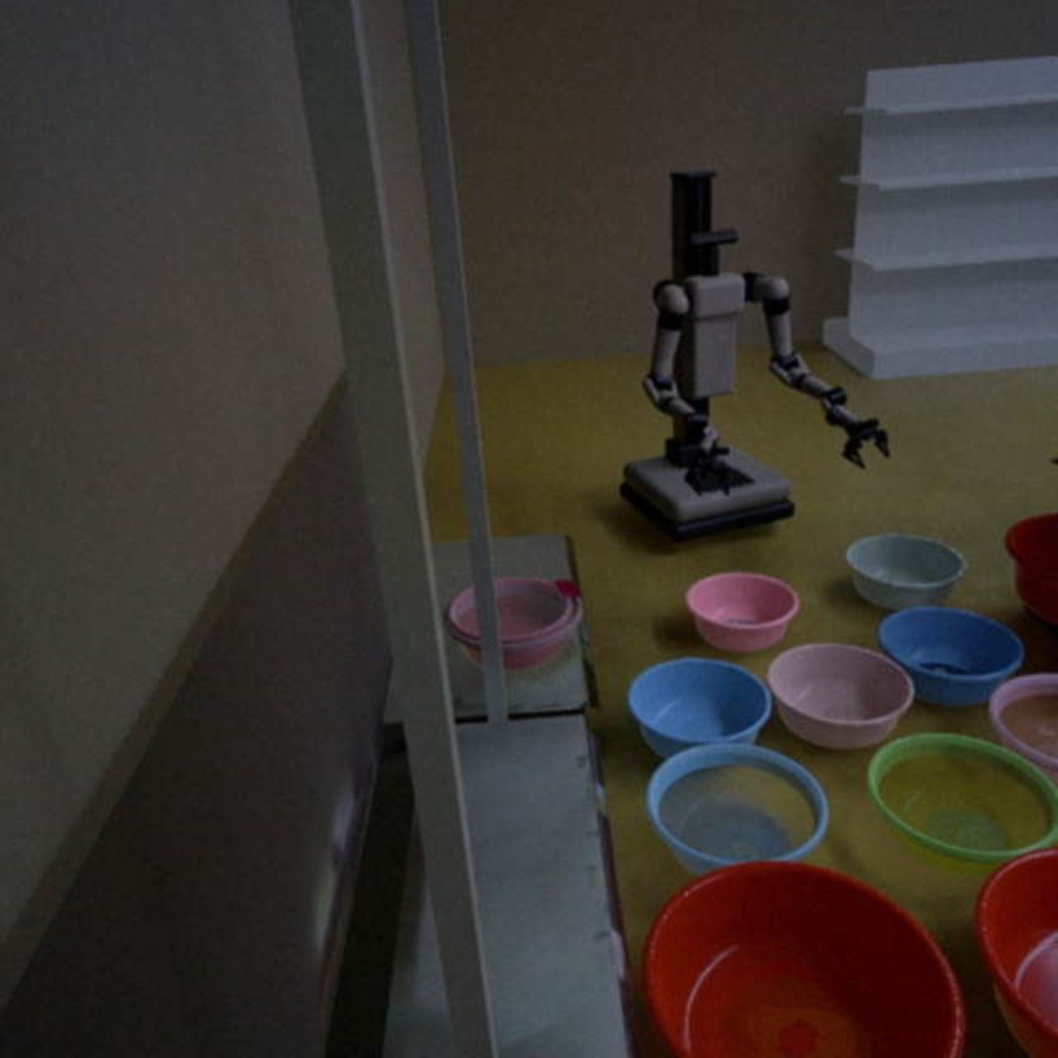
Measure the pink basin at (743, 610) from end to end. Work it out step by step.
Real size ≈ 29.5 cm
Opposite edges: (691, 612), (796, 612)
Size in the image = 796 - 691 = 105 px
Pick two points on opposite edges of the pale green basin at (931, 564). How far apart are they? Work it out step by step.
Real size ≈ 31.7 cm
Opposite edges: (853, 571), (965, 571)
Size in the image = 965 - 853 = 112 px
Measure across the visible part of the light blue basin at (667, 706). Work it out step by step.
Real size ≈ 34.7 cm
Opposite edges: (631, 715), (768, 693)
Size in the image = √((768 - 631)² + (715 - 693)²) = 139 px
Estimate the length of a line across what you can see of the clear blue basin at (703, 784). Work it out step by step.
Real size ≈ 37.2 cm
Opposite edges: (649, 817), (822, 793)
Size in the image = √((822 - 649)² + (817 - 793)²) = 175 px
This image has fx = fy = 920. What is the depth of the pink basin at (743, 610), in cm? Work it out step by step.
Distance = focal length × real size / size in the image = 920 × 29.5 / 105 = 258.5 cm
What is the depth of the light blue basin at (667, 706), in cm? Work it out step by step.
Distance = focal length × real size / size in the image = 920 × 34.7 / 139 = 229.7 cm
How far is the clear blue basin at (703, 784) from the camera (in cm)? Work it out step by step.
Distance = focal length × real size / size in the image = 920 × 37.2 / 175 = 195.6 cm
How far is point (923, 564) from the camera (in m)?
2.95
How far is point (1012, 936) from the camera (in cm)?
169.0
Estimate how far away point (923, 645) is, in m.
2.57
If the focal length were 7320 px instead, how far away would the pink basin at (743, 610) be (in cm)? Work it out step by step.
Distance = focal length × real size / size in the image = 7320 × 29.5 / 105 = 2056.6 cm
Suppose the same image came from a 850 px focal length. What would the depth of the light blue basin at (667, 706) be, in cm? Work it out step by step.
Distance = focal length × real size / size in the image = 850 × 34.7 / 139 = 212.2 cm
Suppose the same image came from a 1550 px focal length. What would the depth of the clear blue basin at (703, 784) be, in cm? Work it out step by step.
Distance = focal length × real size / size in the image = 1550 × 37.2 / 175 = 329.5 cm
